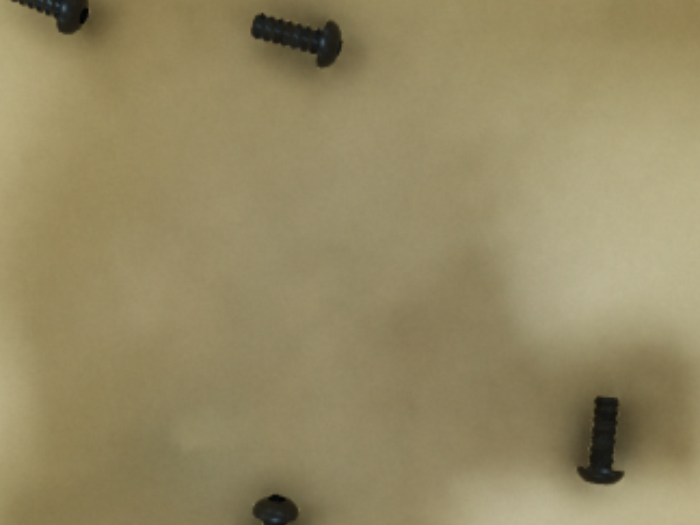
Give the depth of pixel (61, 24) relative to the camera. Answer in centimetres. Round it.
Answer:
26 centimetres
I need to know if pixel (286, 33) is closer than 65 centimetres to the camera. Return a boolean.
Answer:
True
Work out how far pixel (614, 409) is from the camera's viewpoint. Answer in centimetres. Round it.
Answer:
27 centimetres
